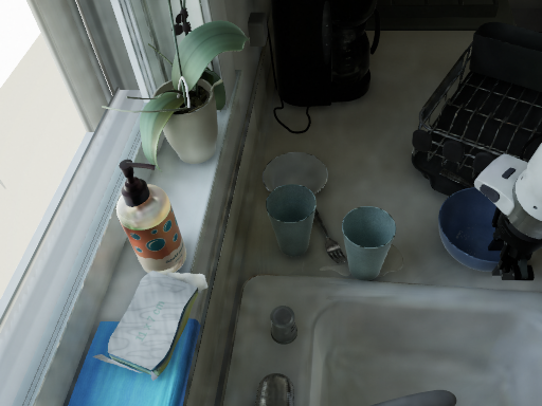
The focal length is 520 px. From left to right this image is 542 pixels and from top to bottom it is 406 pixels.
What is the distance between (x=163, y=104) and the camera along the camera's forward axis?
706 mm

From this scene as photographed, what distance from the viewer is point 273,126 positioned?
123.4 centimetres

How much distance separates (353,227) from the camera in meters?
0.916

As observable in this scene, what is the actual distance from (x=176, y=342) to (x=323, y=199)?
1.804 ft

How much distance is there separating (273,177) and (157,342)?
581 millimetres

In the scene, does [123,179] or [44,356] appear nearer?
[44,356]

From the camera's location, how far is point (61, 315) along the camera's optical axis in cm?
57.7

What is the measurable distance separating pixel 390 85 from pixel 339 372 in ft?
2.317

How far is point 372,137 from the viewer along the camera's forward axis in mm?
1182

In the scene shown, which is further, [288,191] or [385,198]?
[385,198]

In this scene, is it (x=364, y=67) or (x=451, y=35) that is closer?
(x=364, y=67)

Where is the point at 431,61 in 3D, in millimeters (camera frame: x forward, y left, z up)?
(1346, -415, 366)

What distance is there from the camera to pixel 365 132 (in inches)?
47.04

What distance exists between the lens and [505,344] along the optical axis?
93.3 cm

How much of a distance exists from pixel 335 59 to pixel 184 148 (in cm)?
58.5

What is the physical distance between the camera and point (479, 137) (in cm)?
107.9

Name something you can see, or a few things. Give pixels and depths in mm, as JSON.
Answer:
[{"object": "black container", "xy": [493, 49], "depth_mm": 1144}, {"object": "wrapped sponge", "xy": [141, 333], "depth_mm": 592}, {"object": "soap bottle", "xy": [146, 227], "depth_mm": 585}, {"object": "potted plant", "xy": [195, 90], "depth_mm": 738}]

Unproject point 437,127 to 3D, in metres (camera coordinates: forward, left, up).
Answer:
(1.144, -0.367, 0.166)
